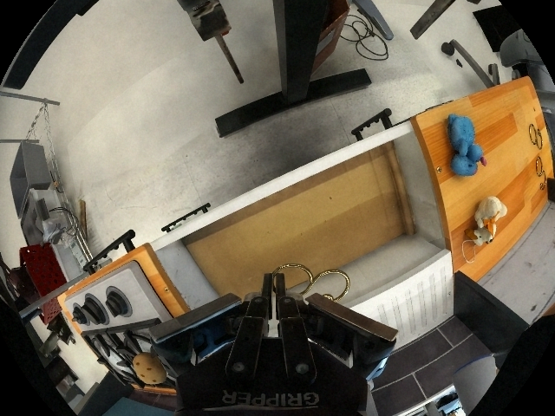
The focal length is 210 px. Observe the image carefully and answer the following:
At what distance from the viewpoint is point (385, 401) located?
0.478 ft

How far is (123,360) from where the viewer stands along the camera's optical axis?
0.217 metres

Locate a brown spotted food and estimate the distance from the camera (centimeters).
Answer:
[157, 371], 18.7 centimeters

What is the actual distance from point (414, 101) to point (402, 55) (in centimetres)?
23.5

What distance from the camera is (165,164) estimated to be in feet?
2.530

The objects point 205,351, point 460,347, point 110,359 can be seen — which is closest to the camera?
point 205,351

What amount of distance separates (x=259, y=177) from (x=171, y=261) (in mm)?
556

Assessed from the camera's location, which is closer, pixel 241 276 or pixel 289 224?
pixel 289 224

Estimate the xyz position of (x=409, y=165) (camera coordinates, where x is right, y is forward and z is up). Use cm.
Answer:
(16.6, 22.3, 5.3)

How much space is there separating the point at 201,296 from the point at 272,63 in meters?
0.812

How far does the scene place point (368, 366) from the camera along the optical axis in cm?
7.4

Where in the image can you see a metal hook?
[322,273]

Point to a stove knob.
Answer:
(89, 306)

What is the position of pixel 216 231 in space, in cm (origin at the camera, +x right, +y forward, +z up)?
(-8.5, 28.2, -3.3)

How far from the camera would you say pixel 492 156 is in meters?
0.162

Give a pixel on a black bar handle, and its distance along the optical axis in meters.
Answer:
(384, 118), 0.315 meters

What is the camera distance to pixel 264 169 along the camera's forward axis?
75.6 centimetres

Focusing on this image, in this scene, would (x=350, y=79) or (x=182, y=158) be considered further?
(x=182, y=158)

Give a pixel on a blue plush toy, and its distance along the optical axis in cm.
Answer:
(466,161), 14.9 cm

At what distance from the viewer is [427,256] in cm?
21.8

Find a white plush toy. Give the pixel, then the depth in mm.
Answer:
[485,233], 158 mm

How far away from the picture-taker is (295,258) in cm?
29.7

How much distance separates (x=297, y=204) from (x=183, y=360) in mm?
225
